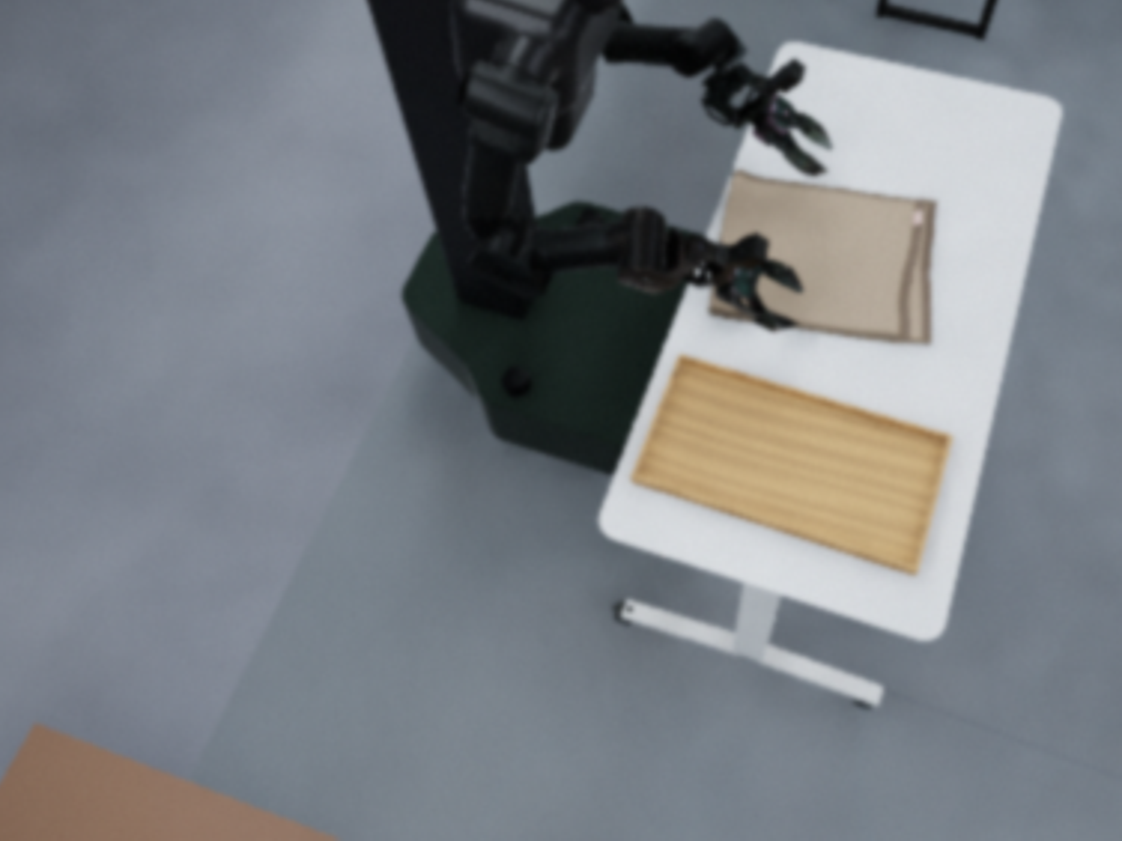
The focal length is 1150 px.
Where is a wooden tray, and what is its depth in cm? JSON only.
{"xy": [825, 451], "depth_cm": 199.9}
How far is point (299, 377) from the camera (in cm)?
305.1
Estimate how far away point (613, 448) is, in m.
2.589
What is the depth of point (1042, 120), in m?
2.326
